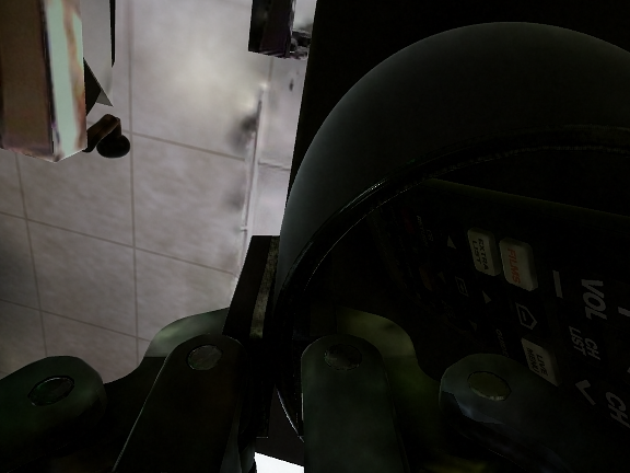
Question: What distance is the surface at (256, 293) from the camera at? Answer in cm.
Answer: approx. 8.7cm

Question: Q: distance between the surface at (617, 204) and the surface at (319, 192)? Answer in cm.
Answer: approx. 11.0cm

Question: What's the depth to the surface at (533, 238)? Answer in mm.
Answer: approx. 89mm

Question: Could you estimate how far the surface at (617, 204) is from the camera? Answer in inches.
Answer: approx. 5.9in

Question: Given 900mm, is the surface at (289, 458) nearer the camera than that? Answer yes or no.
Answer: yes

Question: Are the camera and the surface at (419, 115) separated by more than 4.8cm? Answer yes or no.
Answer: yes

